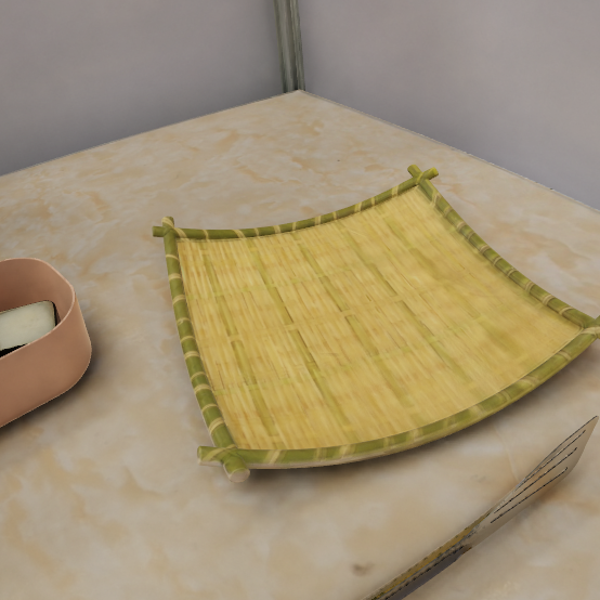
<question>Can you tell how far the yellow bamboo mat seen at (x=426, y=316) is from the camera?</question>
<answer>32.6 centimetres</answer>
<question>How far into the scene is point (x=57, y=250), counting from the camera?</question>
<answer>41.8 centimetres</answer>
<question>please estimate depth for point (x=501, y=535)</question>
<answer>21.8 centimetres</answer>
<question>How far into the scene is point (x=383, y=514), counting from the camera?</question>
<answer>23.3 centimetres</answer>
